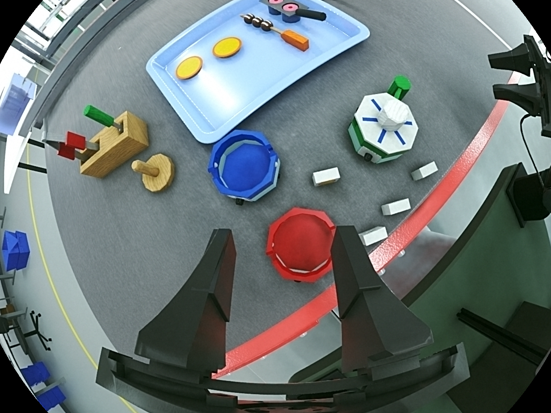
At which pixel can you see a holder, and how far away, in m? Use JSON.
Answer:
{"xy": [132, 143], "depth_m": 0.276}

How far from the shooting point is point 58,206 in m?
0.344

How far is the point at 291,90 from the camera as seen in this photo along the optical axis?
0.941ft

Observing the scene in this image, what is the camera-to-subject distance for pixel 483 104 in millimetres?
242

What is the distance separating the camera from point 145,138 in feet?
0.990

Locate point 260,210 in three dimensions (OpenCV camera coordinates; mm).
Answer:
(-19, 5, 280)

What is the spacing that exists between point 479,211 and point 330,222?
376 mm

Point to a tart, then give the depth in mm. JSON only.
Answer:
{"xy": [233, 48], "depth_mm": 291}

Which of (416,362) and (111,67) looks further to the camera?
(111,67)

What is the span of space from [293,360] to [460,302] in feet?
3.490

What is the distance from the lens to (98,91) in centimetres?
35.1

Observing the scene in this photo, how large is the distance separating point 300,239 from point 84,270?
1.507ft

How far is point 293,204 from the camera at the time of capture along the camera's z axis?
0.275 m

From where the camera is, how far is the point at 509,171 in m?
0.266

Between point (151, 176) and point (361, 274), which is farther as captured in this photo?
point (151, 176)

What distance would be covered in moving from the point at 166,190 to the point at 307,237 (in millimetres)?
219

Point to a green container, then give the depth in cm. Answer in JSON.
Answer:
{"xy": [367, 151], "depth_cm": 23.4}

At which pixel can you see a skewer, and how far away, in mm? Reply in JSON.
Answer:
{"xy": [290, 37], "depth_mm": 271}

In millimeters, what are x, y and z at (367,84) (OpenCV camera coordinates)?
(143, -189, 274)

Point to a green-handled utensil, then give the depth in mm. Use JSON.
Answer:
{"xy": [89, 109], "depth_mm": 185}

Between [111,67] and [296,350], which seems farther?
[296,350]

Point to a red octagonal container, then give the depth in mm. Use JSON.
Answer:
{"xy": [296, 250], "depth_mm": 257}

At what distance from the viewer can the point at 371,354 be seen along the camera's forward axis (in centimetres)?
5.9
